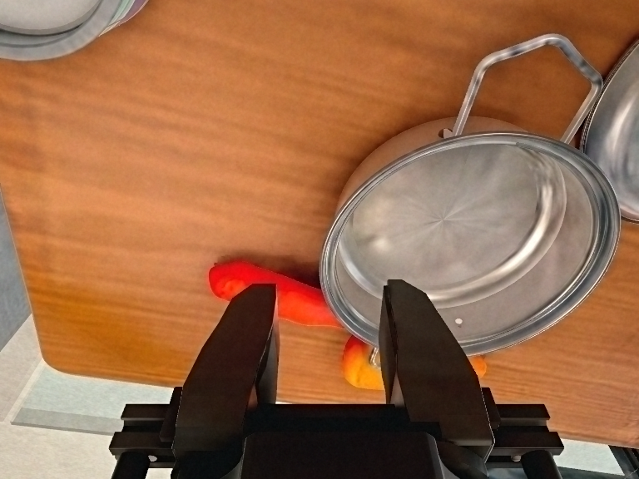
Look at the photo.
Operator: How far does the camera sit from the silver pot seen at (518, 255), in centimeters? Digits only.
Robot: 18.1
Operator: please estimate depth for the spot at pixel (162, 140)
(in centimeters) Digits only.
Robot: 15.0
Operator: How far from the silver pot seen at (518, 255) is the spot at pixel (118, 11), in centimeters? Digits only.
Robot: 16.8
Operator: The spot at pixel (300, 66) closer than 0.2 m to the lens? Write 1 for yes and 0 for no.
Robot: 1
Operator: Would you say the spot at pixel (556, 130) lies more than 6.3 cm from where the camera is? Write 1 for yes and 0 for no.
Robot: 1
